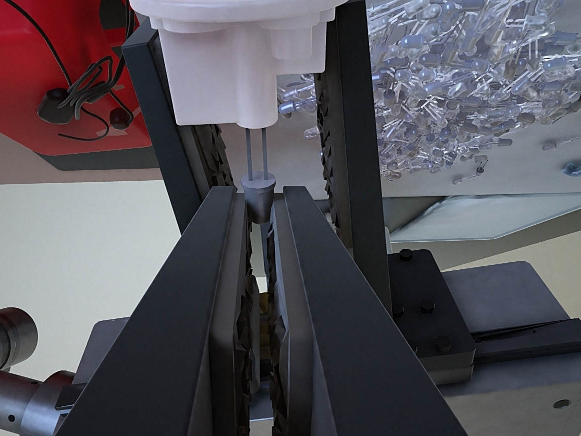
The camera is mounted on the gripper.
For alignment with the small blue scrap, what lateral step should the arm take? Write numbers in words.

right: twenty-six centimetres

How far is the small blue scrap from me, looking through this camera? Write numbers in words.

thirty-five centimetres

